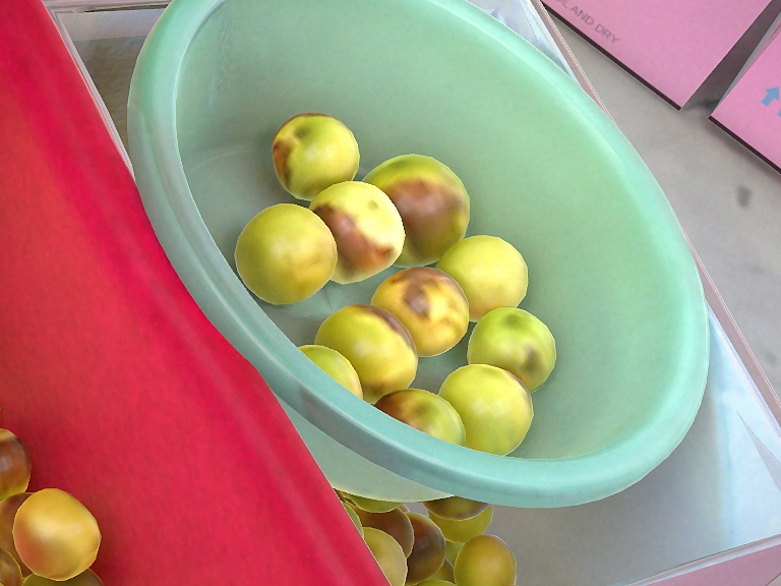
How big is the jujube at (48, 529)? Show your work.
Actual size ~ 3.6 cm
Edges: (22, 503), (87, 568)
Size in the image = sqrt((87 - 22)**2 + (568 - 503)**2) = 92 px
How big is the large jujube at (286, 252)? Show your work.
Actual size ~ 4.3 cm
Edges: (250, 289), (321, 218)
Size in the image = sqrt((321 - 250)**2 + (289 - 218)**2) = 100 px
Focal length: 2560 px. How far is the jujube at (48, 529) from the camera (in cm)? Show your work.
Distance = focal length * actual size / size in the image = 2560 * 3.6 / 92 = 100.2 cm
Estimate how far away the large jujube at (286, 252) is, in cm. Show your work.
Distance = focal length * actual size / size in the image = 2560 * 4.3 / 100 = 110.1 cm
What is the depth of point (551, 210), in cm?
118.0
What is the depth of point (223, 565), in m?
0.973
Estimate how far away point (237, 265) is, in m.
1.101
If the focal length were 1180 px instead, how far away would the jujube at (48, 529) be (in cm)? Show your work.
Distance = focal length * actual size / size in the image = 1180 * 3.6 / 92 = 46.2 cm
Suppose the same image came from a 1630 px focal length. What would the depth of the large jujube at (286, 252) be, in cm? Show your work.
Distance = focal length * actual size / size in the image = 1630 * 4.3 / 100 = 70.1 cm
